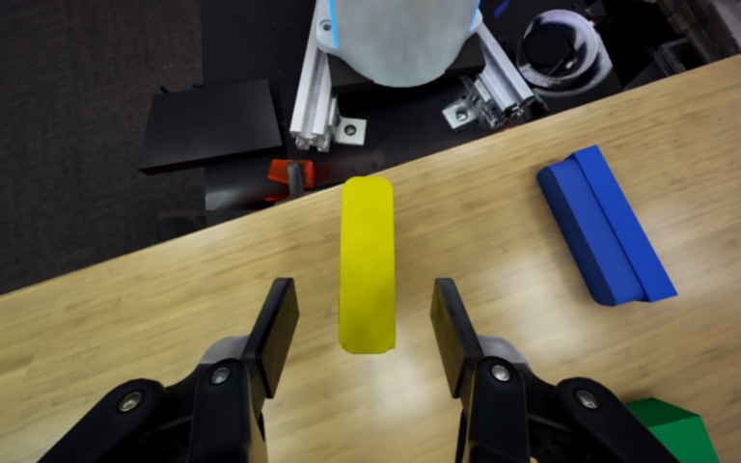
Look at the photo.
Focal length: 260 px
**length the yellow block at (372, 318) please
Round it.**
9 centimeters

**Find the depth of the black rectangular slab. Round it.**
33 centimeters

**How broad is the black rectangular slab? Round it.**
10 centimeters

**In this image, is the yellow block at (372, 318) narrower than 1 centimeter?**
no

